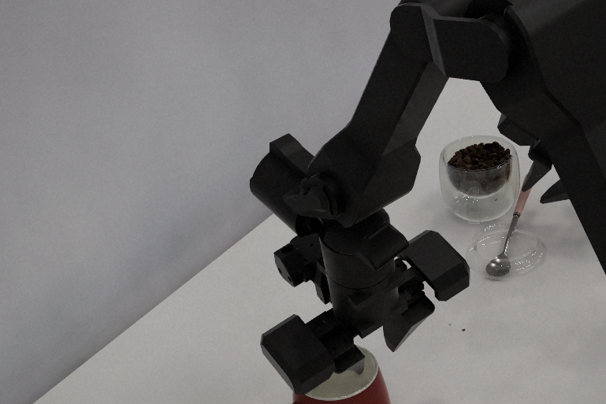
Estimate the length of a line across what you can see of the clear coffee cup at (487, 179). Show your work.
True size ≈ 9.3 cm
Edges: (439, 179), (519, 179)
Apparent size = 519 - 439 = 80 px
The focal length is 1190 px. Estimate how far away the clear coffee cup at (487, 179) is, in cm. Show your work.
Distance from the camera = focal length · true size / apparent size = 1190 · 9.3 / 80 = 138.3 cm
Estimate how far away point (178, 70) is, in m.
1.315
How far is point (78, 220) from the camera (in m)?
1.254
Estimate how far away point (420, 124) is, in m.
0.823
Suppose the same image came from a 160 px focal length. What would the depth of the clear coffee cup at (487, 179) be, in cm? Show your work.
Distance from the camera = focal length · true size / apparent size = 160 · 9.3 / 80 = 18.6 cm
